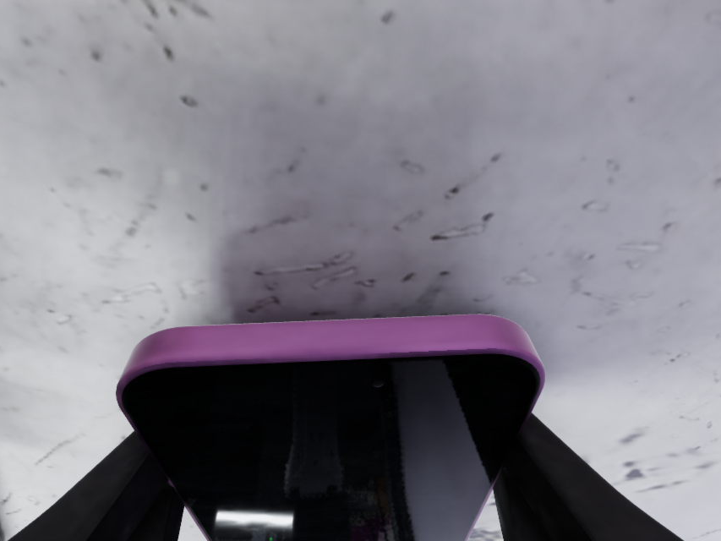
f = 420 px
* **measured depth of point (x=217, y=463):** 3.2 in
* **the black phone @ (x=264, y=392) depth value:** 2.6 in
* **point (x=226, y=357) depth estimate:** 2.4 in
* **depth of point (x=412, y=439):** 3.1 in
